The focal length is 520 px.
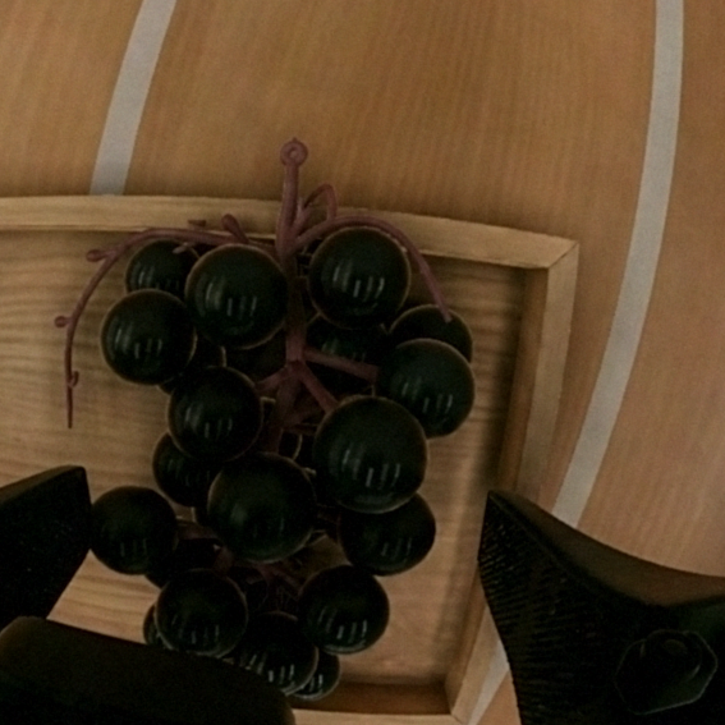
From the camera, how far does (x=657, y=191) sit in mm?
139

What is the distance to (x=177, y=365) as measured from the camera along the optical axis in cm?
10.0

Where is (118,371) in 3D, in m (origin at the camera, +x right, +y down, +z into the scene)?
(-0.049, 0.002, 0.096)

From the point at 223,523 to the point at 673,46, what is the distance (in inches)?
7.61

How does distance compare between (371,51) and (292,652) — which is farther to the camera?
(371,51)

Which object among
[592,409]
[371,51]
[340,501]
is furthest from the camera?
[592,409]

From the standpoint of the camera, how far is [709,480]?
15.9 cm

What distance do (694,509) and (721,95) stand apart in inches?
5.88

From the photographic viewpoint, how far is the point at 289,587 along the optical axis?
12.0 cm

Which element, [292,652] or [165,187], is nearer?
[292,652]

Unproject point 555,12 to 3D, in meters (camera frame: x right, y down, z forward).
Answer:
(0.062, -0.109, 0.128)

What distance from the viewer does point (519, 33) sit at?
130 millimetres

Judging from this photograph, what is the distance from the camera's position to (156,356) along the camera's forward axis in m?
0.095

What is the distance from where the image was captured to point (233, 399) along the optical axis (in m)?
0.098

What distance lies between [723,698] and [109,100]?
198 millimetres

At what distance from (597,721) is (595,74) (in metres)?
0.164

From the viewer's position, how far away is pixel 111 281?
128 millimetres

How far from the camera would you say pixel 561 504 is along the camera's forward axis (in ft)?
0.514

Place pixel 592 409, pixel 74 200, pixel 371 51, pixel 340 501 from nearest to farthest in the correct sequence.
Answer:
pixel 340 501 < pixel 74 200 < pixel 371 51 < pixel 592 409

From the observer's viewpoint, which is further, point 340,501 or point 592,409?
point 592,409

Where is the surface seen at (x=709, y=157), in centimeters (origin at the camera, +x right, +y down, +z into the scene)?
(11.8, -6.8, 13.8)

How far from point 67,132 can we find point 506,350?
14.6 centimetres

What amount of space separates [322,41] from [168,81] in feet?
0.153
